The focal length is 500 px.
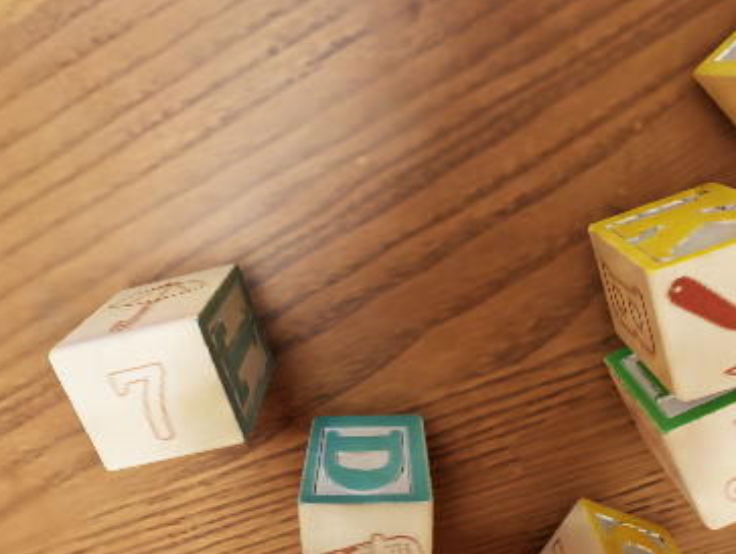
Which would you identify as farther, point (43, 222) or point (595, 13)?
point (43, 222)

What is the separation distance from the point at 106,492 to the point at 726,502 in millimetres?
158

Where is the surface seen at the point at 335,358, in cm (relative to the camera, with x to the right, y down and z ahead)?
(-0.8, 2.0, 13.3)

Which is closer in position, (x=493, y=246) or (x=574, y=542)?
(x=493, y=246)

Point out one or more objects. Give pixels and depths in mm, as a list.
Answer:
- cube (359, 465): 123 mm

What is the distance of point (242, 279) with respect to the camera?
0.122 meters

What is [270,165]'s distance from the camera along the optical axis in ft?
0.372

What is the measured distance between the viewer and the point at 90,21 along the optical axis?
0.102 meters

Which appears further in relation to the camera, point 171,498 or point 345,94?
point 171,498

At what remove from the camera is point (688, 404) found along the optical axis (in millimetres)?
106

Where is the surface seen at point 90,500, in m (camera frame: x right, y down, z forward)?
(-0.079, 0.063, 0.153)

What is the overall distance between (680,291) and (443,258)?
0.050m

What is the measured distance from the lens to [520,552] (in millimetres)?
158

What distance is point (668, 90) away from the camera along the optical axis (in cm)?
10.5

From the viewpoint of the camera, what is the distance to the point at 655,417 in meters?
0.108

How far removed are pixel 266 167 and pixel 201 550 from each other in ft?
0.391

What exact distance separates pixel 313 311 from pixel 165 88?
62mm

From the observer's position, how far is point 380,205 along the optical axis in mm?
117
